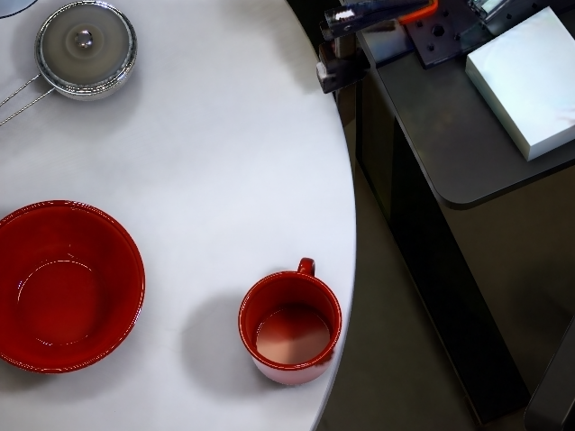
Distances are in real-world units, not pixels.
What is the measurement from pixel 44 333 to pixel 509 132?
46.5cm

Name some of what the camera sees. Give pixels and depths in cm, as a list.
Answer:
- white box (526,66): 190.5 cm
- silver small pan (112,88): 205.8 cm
- red bowl (47,258): 201.8 cm
- red mug (298,320): 199.2 cm

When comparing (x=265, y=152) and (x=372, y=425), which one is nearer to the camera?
(x=265, y=152)

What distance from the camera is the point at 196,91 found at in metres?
2.07

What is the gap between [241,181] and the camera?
2042mm

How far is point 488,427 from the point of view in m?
2.71

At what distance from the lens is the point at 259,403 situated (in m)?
1.97

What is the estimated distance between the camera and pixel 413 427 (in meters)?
2.71

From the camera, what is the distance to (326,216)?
2.03 m

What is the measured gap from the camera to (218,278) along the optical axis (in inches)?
79.23

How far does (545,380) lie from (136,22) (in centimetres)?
77.9

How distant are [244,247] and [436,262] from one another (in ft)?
2.37

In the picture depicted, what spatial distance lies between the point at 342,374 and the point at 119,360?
0.78 m

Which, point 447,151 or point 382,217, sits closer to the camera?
point 447,151

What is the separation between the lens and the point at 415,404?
272.0 cm

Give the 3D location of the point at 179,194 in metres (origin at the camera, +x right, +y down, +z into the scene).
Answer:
(-0.101, -0.020, 2.040)

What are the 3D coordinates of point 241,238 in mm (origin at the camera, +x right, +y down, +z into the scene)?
(-43, 21, 2024)
